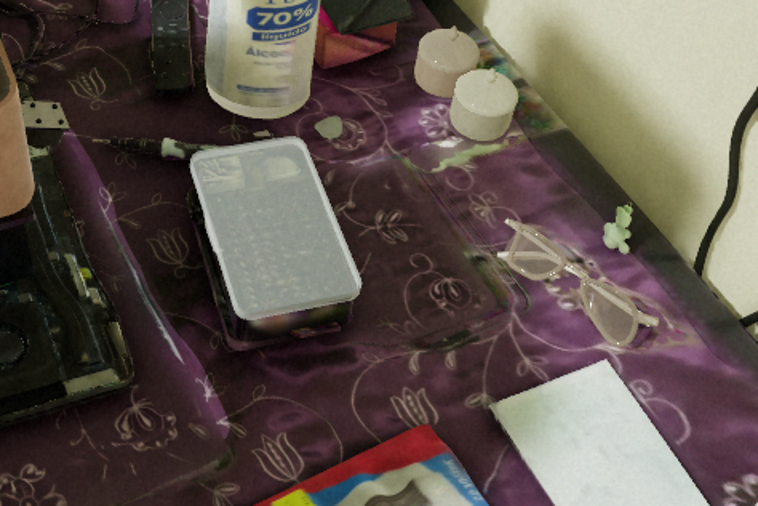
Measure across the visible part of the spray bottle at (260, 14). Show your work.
True size ≈ 8.9 cm
Edge pixels: (209, 9), (318, 20)
Size in pixels = √((318 - 209)² + (20 - 9)²) = 110 px
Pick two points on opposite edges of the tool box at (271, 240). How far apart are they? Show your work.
True size ≈ 10.7 cm
Edge pixels: (203, 260), (337, 221)
Size in pixels = √((337 - 203)² + (260 - 221)²) = 140 px
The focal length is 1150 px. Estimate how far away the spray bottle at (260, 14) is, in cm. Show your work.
Depth = focal length · true size / size in pixels = 1150 · 8.9 / 110 = 93.0 cm
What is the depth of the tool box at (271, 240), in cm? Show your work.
Depth = focal length · true size / size in pixels = 1150 · 10.7 / 140 = 87.9 cm
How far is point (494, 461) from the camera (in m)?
0.778
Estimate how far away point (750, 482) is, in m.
0.779
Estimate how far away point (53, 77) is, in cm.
102.1
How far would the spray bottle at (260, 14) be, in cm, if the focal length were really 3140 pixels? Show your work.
Depth = focal length · true size / size in pixels = 3140 · 8.9 / 110 = 254.1 cm
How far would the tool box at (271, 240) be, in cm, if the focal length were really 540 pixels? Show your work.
Depth = focal length · true size / size in pixels = 540 · 10.7 / 140 = 41.3 cm
